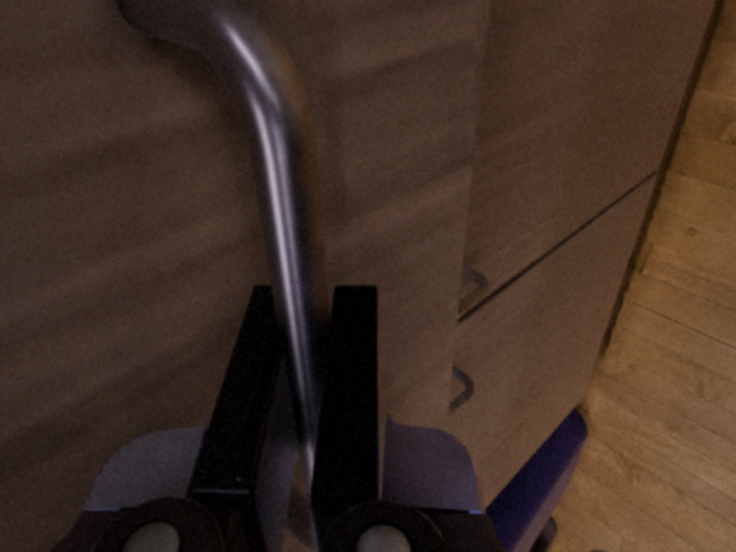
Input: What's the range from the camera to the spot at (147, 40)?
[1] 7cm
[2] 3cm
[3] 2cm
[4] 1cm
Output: 1
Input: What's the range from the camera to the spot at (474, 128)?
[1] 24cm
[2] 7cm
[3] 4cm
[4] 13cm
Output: 4
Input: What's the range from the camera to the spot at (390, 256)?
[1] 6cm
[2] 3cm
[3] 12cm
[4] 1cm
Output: 3
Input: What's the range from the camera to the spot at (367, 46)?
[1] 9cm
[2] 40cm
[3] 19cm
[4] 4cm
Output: 1
